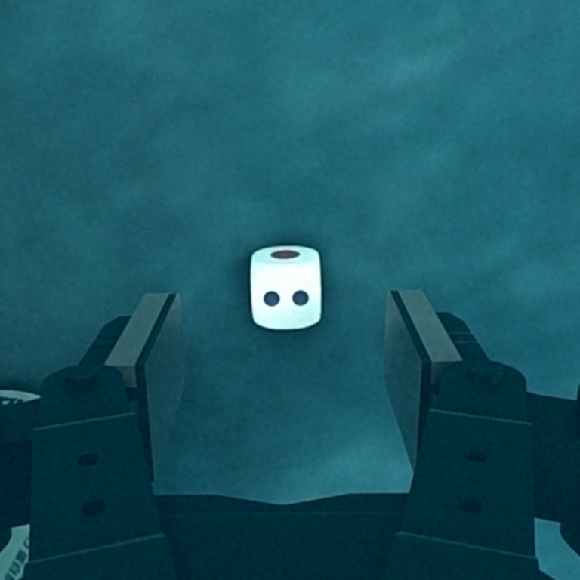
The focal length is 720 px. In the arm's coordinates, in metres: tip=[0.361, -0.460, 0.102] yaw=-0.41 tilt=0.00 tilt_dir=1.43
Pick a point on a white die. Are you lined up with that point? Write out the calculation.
White die: at (280, 292)
Spot straight below the gripper: (283, 294)
Offset right in the image ≈ -0.001 m
Offset up in the image ≈ 0.000 m
Image right, in the arm's axes = (cos(yaw), sin(yaw)) = (cos(-0.41), sin(-0.41)) = (0.917, -0.399)
Image up, in the arm's axes = (-sin(yaw), cos(yaw)) = (0.399, 0.917)
Move = offset right × image right + offset up × image up = -0.001 × (0.917, -0.399) + 0.000 × (0.399, 0.917) = (-0.001, 0.000) m
Goal = tip + move = (0.361, -0.460) + (-0.001, 0.000) = (0.360, -0.460) m
Length of the move = √((-0.001)² + 0.000²) = 0.001 m
Lined up (within 0.02 m)? 0.001 < 0.02, so yes
